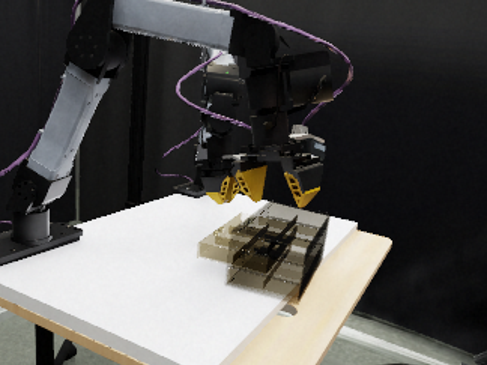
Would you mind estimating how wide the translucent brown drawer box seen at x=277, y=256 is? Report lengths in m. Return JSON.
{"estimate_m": 0.222}
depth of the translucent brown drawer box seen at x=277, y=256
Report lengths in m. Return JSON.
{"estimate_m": 0.743}
